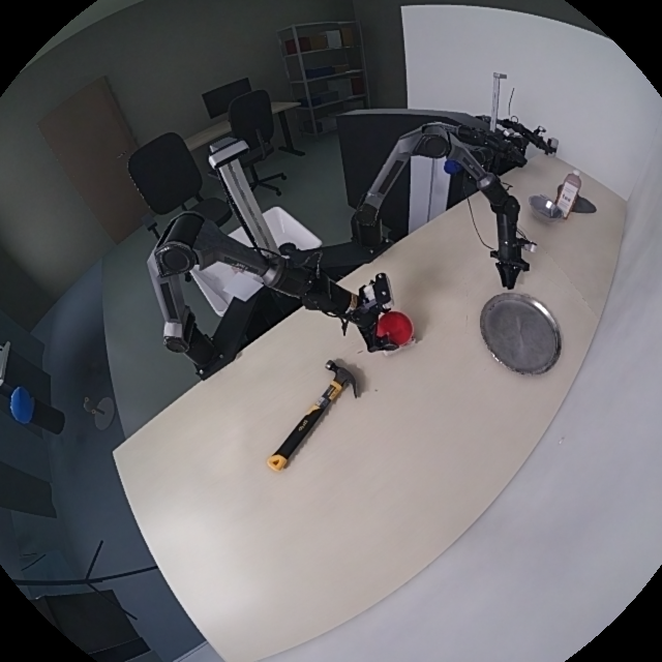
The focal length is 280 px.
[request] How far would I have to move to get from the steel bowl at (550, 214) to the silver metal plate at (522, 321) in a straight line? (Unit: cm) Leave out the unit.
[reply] 66.6
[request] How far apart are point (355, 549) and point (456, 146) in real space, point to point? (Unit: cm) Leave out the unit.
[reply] 87.7
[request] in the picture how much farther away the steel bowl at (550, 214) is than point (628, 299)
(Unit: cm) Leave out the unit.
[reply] 44.6
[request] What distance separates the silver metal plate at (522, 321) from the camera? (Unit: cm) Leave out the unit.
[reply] 65.1
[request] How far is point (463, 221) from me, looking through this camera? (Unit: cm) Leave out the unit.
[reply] 89.5
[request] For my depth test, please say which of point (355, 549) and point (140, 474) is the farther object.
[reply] point (140, 474)
